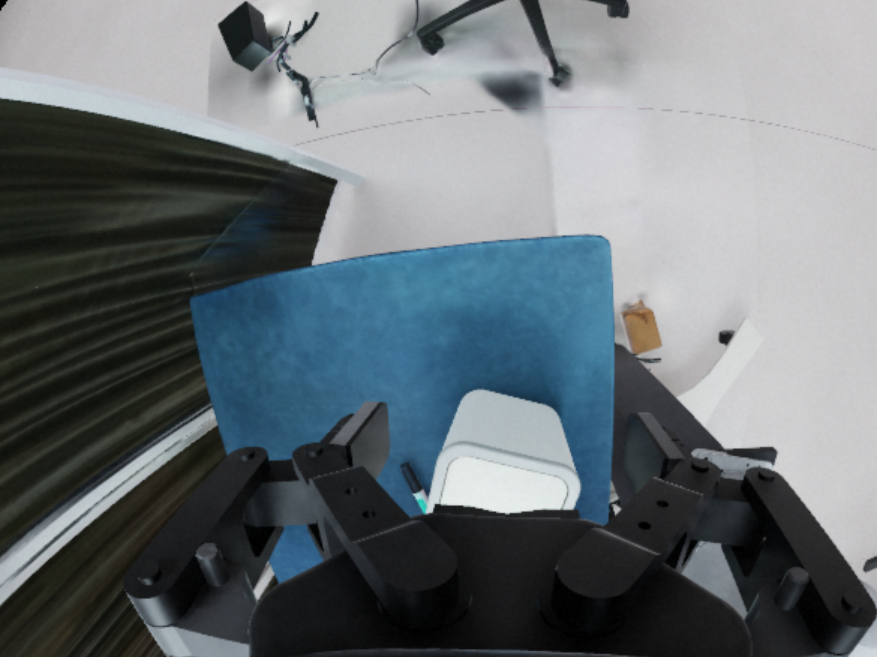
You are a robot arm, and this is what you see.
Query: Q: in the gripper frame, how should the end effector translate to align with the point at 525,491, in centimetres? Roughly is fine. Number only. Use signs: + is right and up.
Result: 2, -16
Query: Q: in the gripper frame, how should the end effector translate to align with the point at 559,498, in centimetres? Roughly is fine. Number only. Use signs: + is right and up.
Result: 5, -17
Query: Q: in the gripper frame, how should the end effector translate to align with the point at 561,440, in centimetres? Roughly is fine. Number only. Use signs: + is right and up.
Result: 6, -13
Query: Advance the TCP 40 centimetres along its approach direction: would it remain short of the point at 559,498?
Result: No
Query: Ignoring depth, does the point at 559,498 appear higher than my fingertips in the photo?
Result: No
